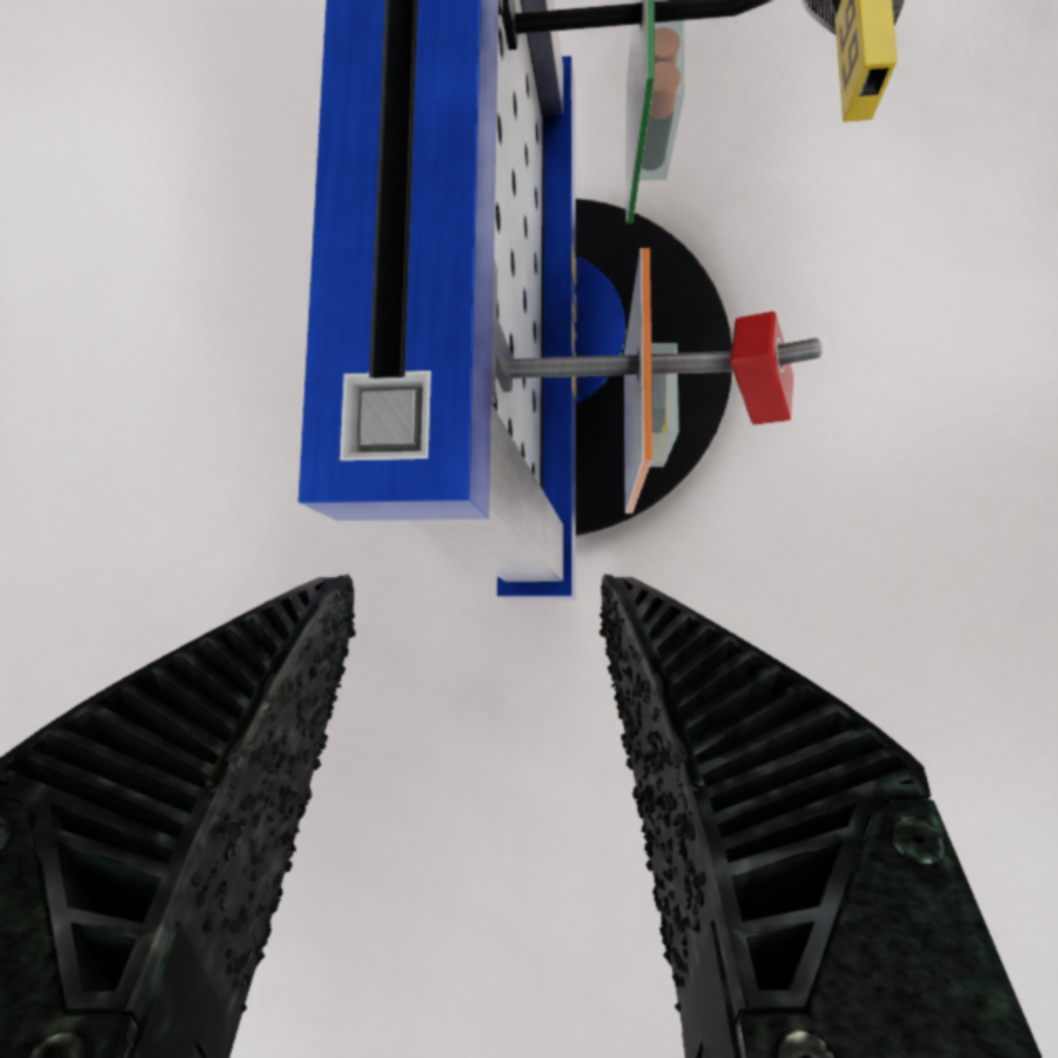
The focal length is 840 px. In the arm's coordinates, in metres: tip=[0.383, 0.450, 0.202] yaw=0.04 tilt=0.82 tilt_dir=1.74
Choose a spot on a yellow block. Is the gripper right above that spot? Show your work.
Yellow block: at (858, 50)
Spot straight below the gripper: (581, 635)
Error right in the image ≈ 0.076 m
Error up in the image ≈ 0.123 m
Image right, in the arm's axes = (cos(yaw), sin(yaw)) = (cos(0.04), sin(0.04)) = (0.999, 0.040)
Image up, in the arm's axes = (-sin(yaw), cos(yaw)) = (-0.040, 0.999)
Move = error right × image right + error up × image up = 0.076 × (0.999, 0.040) + 0.123 × (-0.040, 0.999) = (0.071, 0.126) m
New position = tip + move = (0.383, 0.450) + (0.071, 0.126) = (0.454, 0.576) m
Length of the move = √(0.071² + 0.126²) = 0.145 m
Lined up (within 0.02 m)? 0.145 ≥ 0.02, so no
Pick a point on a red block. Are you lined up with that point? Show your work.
Red block: at (762, 387)
Spot straight below the gripper: (581, 635)
Error right in the image ≈ 0.056 m
Error up in the image ≈ 0.055 m
Image right, in the arm's axes = (cos(yaw), sin(yaw)) = (cos(0.04), sin(0.04)) = (0.999, 0.040)
Image up, in the arm's axes = (-sin(yaw), cos(yaw)) = (-0.040, 0.999)
Move = error right × image right + error up × image up = 0.056 × (0.999, 0.040) + 0.055 × (-0.040, 0.999) = (0.054, 0.057) m
New position = tip + move = (0.383, 0.450) + (0.054, 0.057) = (0.437, 0.507) m
Length of the move = √(0.054² + 0.057²) = 0.079 m
Lined up (within 0.02 m)? 0.079 ≥ 0.02, so no
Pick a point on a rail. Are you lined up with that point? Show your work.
Rail: at (433, 307)
Spot straight below the gripper: (581, 635)
Error right in the image ≈ -0.004 m
Error up in the image ≈ 0.040 m
Image right, in the arm's axes = (cos(yaw), sin(yaw)) = (cos(0.04), sin(0.04)) = (0.999, 0.040)
Image up, in the arm's axes = (-sin(yaw), cos(yaw)) = (-0.040, 0.999)
Move = error right × image right + error up × image up = -0.004 × (0.999, 0.040) + 0.040 × (-0.040, 0.999) = (-0.006, 0.040) m
New position = tip + move = (0.383, 0.450) + (-0.006, 0.040) = (0.377, 0.490) m
Length of the move = √((-0.006)² + 0.040²) = 0.040 m
Lined up (within 0.02 m)? 0.040 ≥ 0.02, so no
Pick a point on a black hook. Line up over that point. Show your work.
Black hook: at (532, 21)
Spot straight below the gripper: (581, 635)
Error right in the image ≈ -0.001 m
Error up in the image ≈ 0.162 m
Image right, in the arm's axes = (cos(yaw), sin(yaw)) = (cos(0.04), sin(0.04)) = (0.999, 0.040)
Image up, in the arm's axes = (-sin(yaw), cos(yaw)) = (-0.040, 0.999)
Move = error right × image right + error up × image up = -0.001 × (0.999, 0.040) + 0.162 × (-0.040, 0.999) = (-0.007, 0.162) m
New position = tip + move = (0.383, 0.450) + (-0.007, 0.162) = (0.376, 0.612) m
Length of the move = √((-0.007)² + 0.162²) = 0.162 m
Lined up before moving (within 0.02 m)? 0.162 ≥ 0.02, so no
